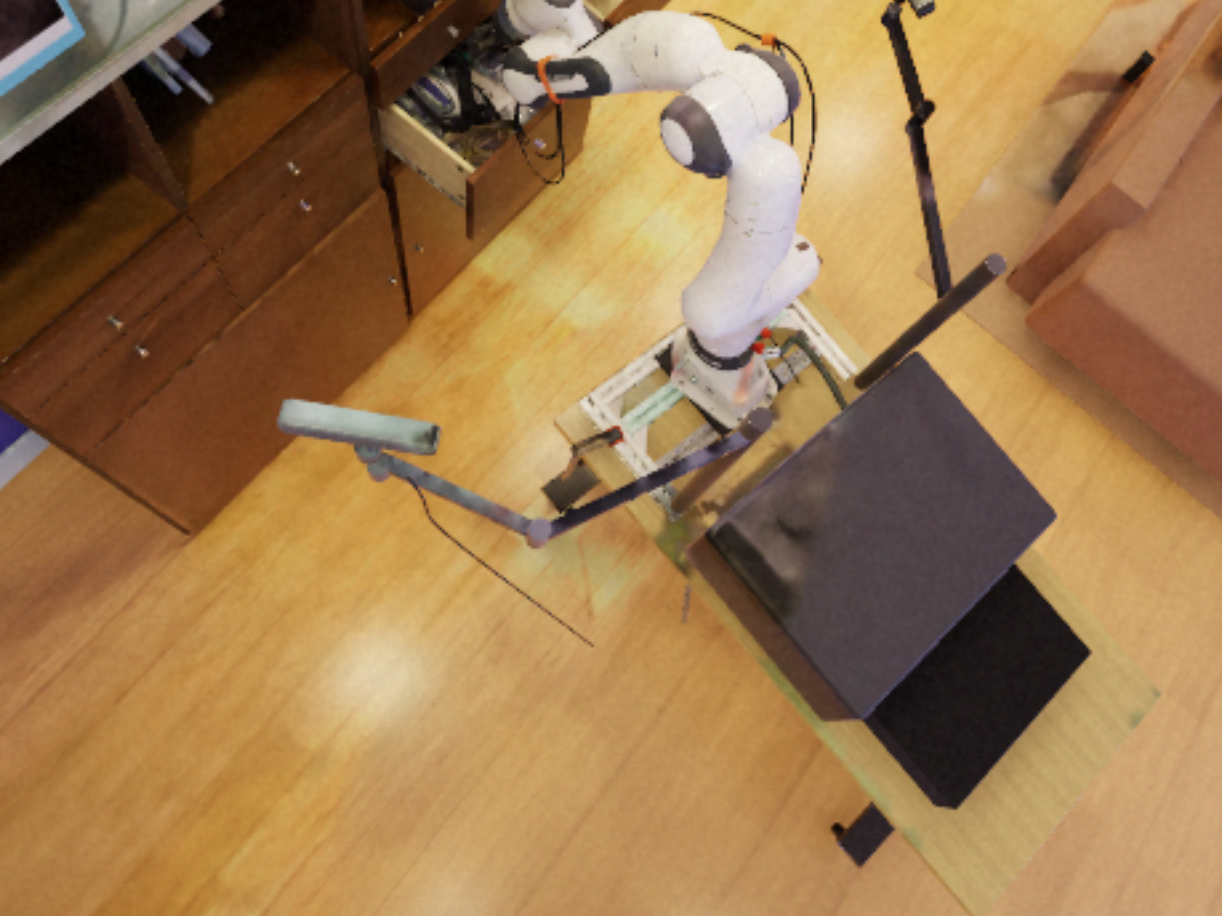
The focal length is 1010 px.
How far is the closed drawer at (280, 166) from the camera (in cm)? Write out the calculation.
True span ≈ 34.5 cm
Edge pixels: (200, 234), (365, 95)
Span in the image = √((365 − 200)² + (234 − 95)²) = 216 px
Distance from the camera = focal length × true span ÷ span in the image = 1010 × 34.5 ÷ 216 = 161.3 cm
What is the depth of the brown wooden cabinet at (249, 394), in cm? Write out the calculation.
True span ≈ 68.8 cm
Edge pixels: (139, 495), (396, 261)
Span in the image = √((396 − 139)² + (495 − 261)²) = 348 px
Distance from the camera = focal length × true span ÷ span in the image = 1010 × 68.8 ÷ 348 = 199.7 cm
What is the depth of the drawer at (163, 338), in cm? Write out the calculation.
True span ≈ 34.4 cm
Edge pixels: (56, 436), (225, 283)
Span in the image = √((225 − 56)² + (436 − 283)²) = 228 px
Distance from the camera = focal length × true span ÷ span in the image = 1010 × 34.4 ÷ 228 = 152.4 cm
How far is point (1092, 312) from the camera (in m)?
2.781
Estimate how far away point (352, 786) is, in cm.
227.5
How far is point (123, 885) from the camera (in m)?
2.115
